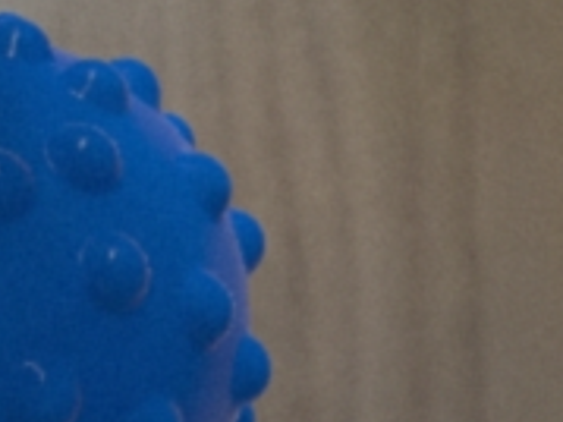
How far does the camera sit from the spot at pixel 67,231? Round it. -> 26cm
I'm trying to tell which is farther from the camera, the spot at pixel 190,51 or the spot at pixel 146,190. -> The spot at pixel 190,51
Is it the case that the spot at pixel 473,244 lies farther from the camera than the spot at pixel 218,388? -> Yep
